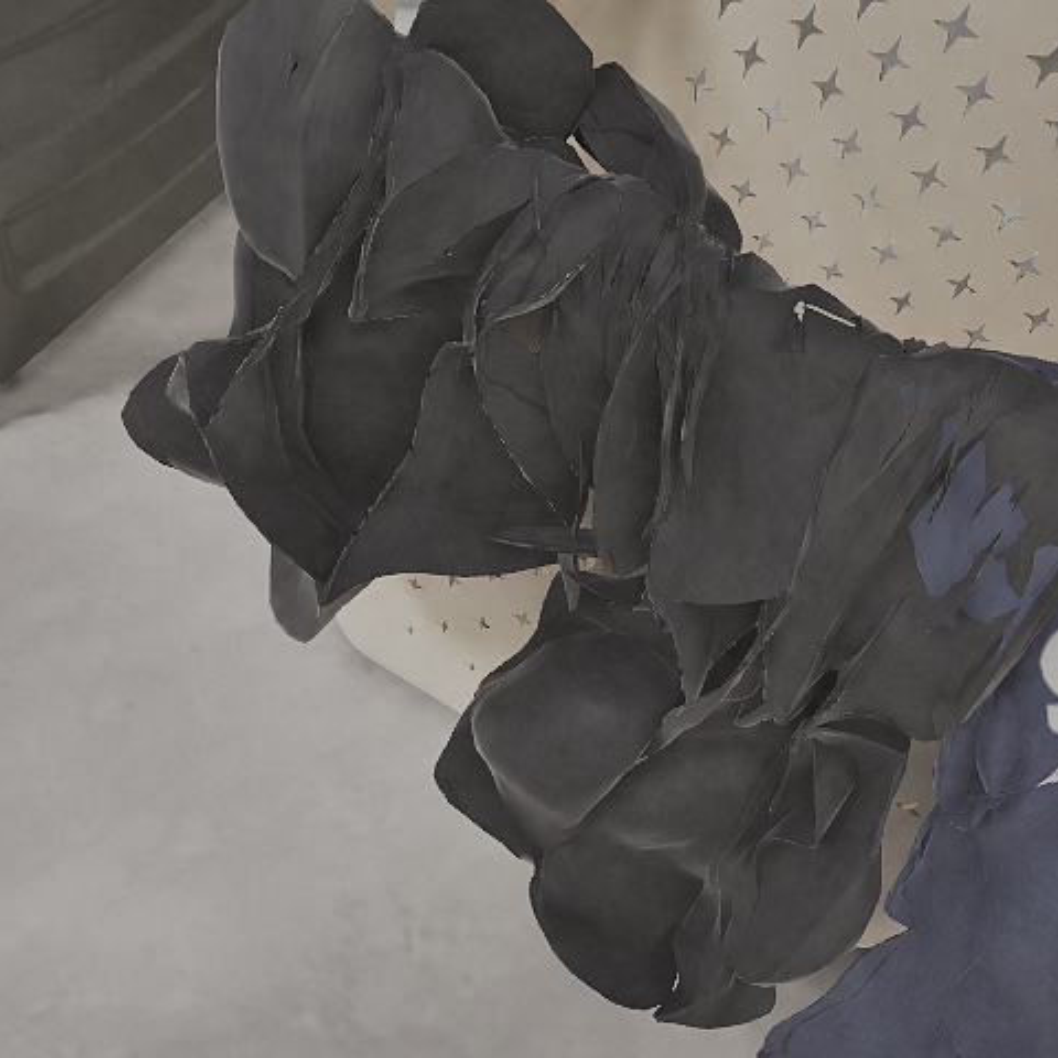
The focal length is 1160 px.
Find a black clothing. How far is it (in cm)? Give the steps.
Pixel: (336, 358)
Opposite edges: (339, 612), (399, 33)
Apparent size = √((399 - 339)² + (612 - 33)²) = 582 px
True size ≈ 16.2 cm
Distance from the camera = focal length × true size / apparent size = 1160 × 16.2 / 582 = 32.3 cm
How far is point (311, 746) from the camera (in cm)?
57.4
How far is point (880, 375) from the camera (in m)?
0.277
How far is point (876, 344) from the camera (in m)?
0.281
